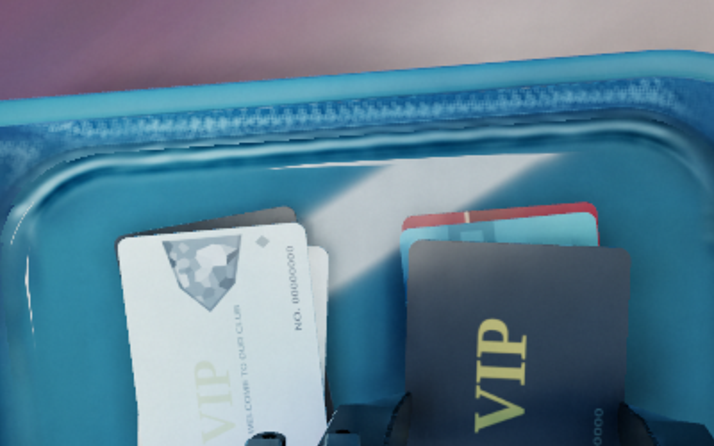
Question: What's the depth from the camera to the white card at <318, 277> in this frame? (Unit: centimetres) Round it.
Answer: 27 cm

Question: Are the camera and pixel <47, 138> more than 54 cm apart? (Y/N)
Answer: N

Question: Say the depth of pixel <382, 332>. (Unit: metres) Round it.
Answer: 0.27 m

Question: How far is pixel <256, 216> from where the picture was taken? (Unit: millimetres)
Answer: 271 mm

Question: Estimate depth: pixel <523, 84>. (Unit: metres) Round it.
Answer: 0.19 m

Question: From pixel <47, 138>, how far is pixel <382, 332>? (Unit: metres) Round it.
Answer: 0.10 m

